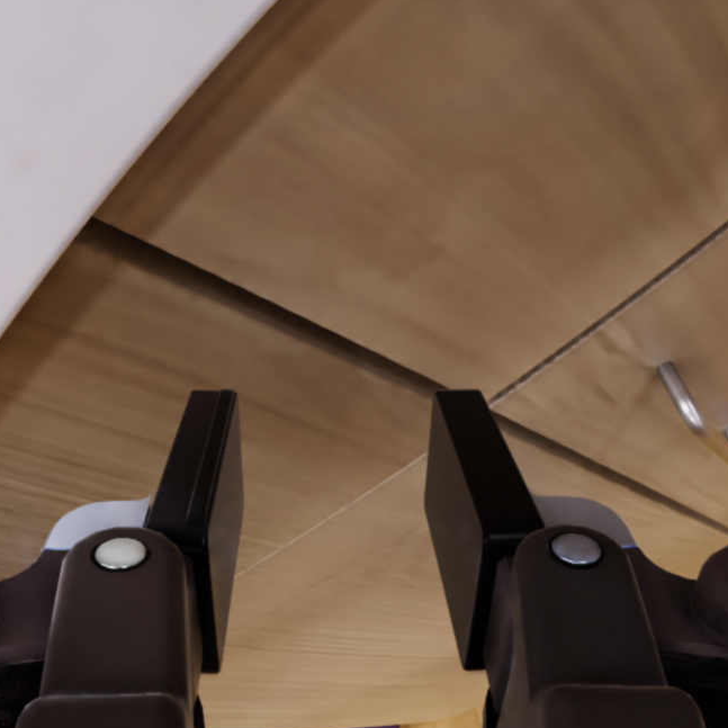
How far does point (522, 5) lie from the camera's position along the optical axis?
129mm

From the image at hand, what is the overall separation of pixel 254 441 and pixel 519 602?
16.6cm

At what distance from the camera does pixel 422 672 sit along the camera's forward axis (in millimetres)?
548

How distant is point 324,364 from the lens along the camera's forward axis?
200 millimetres

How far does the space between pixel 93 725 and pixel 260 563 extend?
26.2 cm

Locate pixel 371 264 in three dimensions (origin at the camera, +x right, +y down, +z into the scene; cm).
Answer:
(0.2, -2.4, 17.6)

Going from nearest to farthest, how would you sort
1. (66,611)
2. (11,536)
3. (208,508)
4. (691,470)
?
(66,611) < (208,508) < (11,536) < (691,470)

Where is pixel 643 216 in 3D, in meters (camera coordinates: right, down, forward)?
(0.076, -0.039, 0.188)

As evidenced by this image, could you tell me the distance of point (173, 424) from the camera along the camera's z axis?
0.671 ft

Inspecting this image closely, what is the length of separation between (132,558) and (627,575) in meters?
0.046

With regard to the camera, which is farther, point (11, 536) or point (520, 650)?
point (11, 536)

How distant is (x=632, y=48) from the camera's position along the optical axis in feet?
0.469

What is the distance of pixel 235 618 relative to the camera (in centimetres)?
34.3

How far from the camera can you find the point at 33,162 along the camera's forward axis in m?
0.095

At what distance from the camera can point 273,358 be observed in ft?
0.633

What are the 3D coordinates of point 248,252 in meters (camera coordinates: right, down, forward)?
(-0.026, -0.025, 0.162)

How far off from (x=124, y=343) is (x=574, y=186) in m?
0.117

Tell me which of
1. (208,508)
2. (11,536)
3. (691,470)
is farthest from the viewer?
(691,470)

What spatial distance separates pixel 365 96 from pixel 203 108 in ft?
0.104

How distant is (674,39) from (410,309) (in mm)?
95

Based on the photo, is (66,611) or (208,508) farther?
(208,508)

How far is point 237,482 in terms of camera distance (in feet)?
0.344
